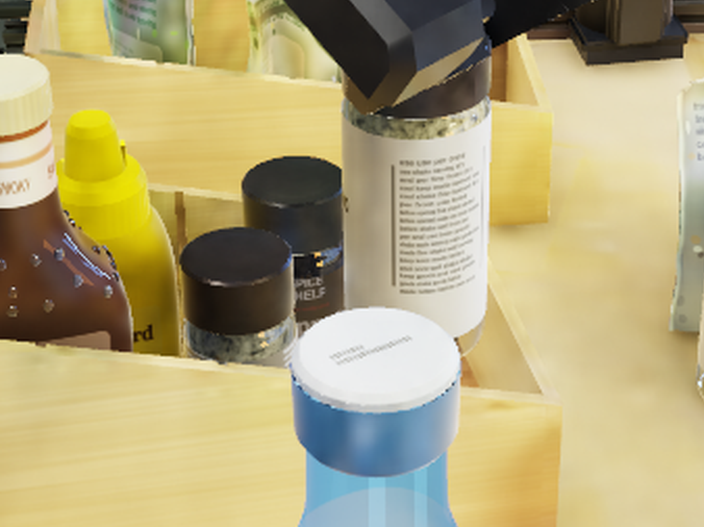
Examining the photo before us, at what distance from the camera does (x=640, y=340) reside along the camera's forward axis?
0.896 meters

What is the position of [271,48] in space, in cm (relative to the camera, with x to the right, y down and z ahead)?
(-4.1, -11.0, 98.1)

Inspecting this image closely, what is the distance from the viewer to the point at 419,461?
0.463 meters

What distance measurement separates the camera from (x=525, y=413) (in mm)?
738

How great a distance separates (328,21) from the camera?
1.931ft

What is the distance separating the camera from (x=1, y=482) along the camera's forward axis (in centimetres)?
70.6

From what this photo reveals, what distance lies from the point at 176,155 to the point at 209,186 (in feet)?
0.080

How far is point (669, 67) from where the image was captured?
114.4cm

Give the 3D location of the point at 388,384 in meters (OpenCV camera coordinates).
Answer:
(0.009, 0.029, 0.455)

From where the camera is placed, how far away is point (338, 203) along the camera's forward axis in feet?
2.528

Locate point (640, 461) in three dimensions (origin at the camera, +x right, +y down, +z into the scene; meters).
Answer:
(0.123, 0.084, 0.817)

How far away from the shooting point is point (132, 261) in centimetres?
75.9

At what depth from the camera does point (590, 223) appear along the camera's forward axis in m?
0.989
